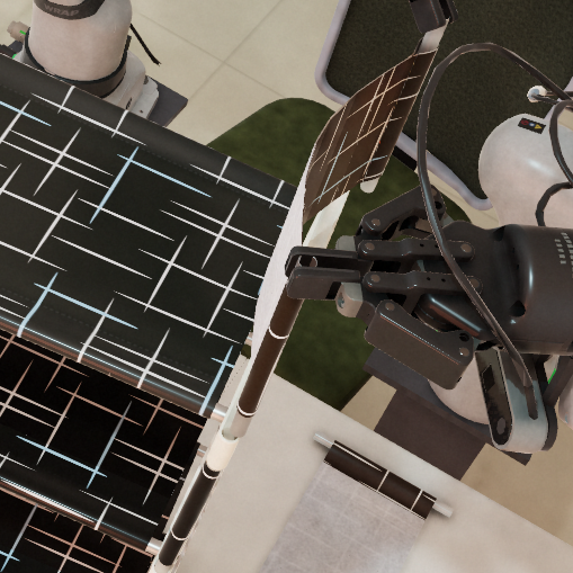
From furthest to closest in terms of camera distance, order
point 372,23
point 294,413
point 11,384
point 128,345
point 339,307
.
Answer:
1. point 372,23
2. point 294,413
3. point 11,384
4. point 128,345
5. point 339,307

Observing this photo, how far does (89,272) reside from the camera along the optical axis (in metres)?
0.998

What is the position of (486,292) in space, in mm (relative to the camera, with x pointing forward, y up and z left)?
(815, -3, -114)

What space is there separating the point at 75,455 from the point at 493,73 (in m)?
1.306

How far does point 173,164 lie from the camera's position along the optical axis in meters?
1.083

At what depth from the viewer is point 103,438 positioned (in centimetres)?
113.9

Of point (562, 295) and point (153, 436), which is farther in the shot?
point (153, 436)

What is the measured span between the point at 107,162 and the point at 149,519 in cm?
27.0

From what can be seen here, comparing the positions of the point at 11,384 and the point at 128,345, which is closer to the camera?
the point at 128,345

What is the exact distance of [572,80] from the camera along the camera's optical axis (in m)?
2.113

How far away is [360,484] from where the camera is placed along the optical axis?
164.1cm

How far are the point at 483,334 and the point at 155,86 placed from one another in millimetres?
1178

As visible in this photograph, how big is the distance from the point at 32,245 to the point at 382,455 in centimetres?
76.6

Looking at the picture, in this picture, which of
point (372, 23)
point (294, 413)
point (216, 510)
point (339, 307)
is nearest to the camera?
point (339, 307)

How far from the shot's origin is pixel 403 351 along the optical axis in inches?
31.26

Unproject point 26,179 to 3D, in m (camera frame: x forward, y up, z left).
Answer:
(1.035, 0.076, 0.184)

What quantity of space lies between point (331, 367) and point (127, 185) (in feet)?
3.496

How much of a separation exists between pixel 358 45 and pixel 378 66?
4.9cm

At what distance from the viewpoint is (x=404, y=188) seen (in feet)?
7.717

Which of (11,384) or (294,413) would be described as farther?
(294,413)

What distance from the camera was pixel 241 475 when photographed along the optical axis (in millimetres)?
1610

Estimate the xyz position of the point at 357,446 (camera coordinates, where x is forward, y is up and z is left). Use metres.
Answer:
(1.674, -0.184, -0.082)

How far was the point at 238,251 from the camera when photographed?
1.046 meters
